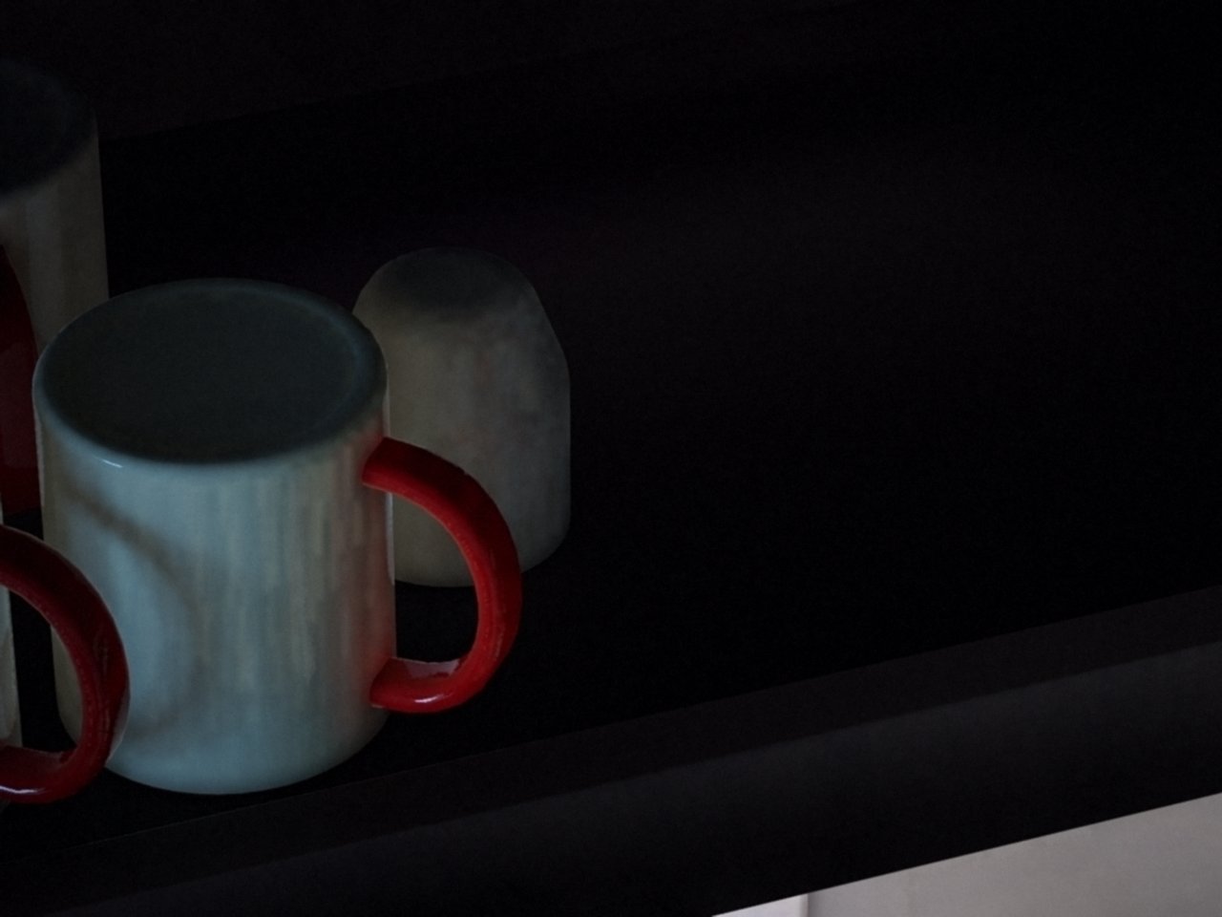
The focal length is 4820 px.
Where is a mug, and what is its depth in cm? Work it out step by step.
Position in the image: (251, 567)
Edges: (210, 278), (338, 766)
Size in pixels = sqrt((338 - 210)^2 + (766 - 278)^2) = 505 px
Real size: about 11.9 cm
Depth = focal length * real size / size in pixels = 4820 * 11.9 / 505 = 113.6 cm
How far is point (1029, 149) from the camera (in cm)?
137.1
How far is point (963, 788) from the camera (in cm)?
117.5
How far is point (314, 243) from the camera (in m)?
1.329
